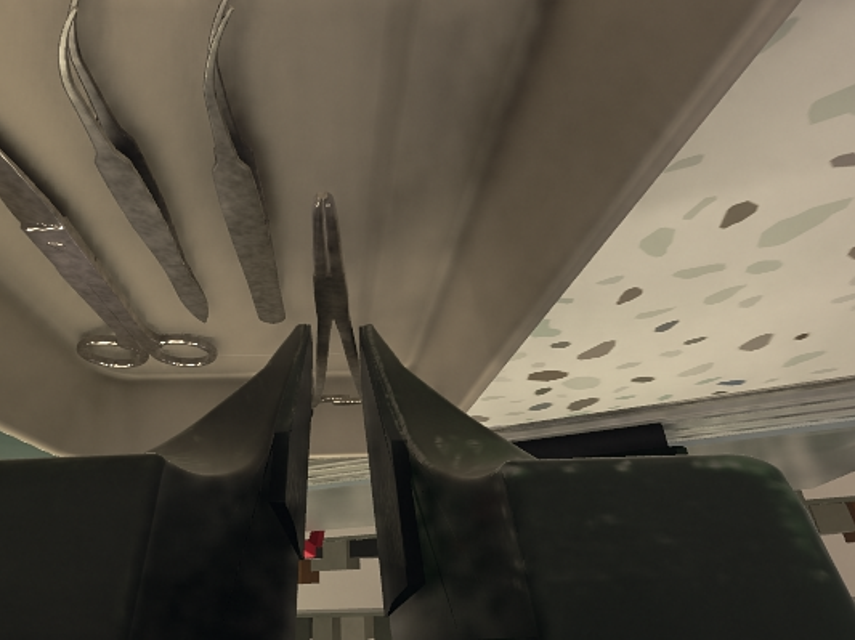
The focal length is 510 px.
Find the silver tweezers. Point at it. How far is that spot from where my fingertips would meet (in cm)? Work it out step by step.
Where the fingertips would meet: at (336, 318), depth ≈ 14.3 cm
Silver tweezers: at (167, 249), depth ≈ 14.2 cm
Ahead = object depth - fingertip depth = 14.2 - 14.3 = -0.1 cm
Right of the fingertips ≈ -4.7 cm
Down from the fingertips ≈ -1.9 cm
Straight-line distance = √(ahead² + right² + down²) = √((-0.1)² + (-4.7)² + (-1.9)²) = 5.1 cm
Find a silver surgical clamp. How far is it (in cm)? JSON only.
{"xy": [334, 299], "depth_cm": 11.1}
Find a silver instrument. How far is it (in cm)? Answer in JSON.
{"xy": [249, 231], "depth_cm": 13.6}
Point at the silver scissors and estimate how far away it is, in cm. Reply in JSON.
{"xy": [15, 185], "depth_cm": 11.9}
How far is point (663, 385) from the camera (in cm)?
29.3
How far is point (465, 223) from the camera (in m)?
0.146
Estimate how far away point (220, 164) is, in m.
0.111
